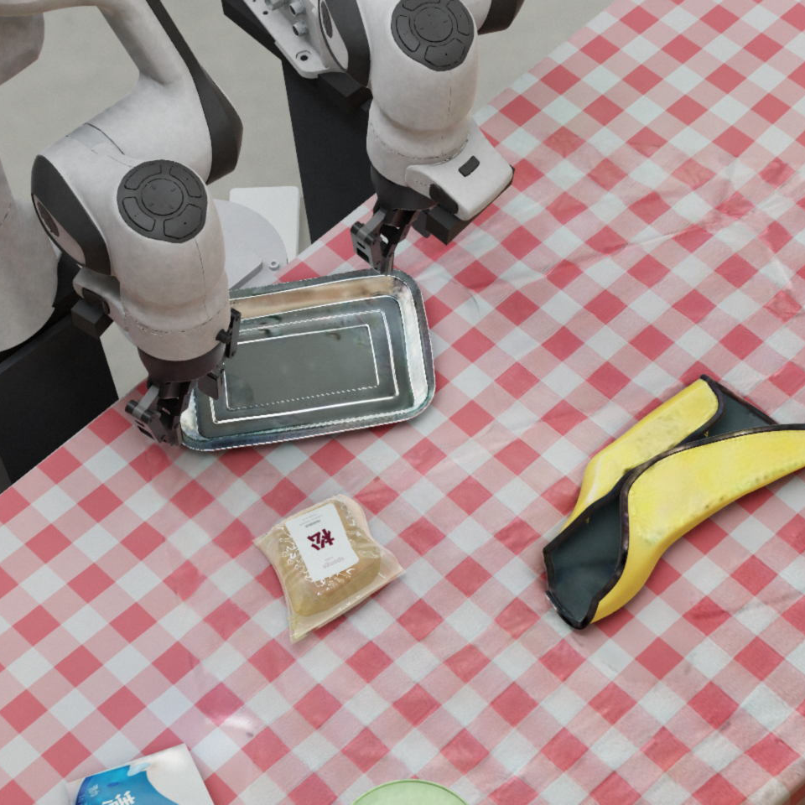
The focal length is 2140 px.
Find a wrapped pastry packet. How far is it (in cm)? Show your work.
Position in the image: (348, 563)
Edges: (289, 516), (349, 609)
Size in the image = √((349 − 289)² + (609 − 516)²) = 111 px
Actual size ≈ 9.9 cm
Depth = focal length × actual size / size in the image = 2140 × 9.9 / 111 = 190.9 cm
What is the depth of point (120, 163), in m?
1.673
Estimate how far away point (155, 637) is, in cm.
188.6
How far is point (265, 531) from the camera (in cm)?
194.5
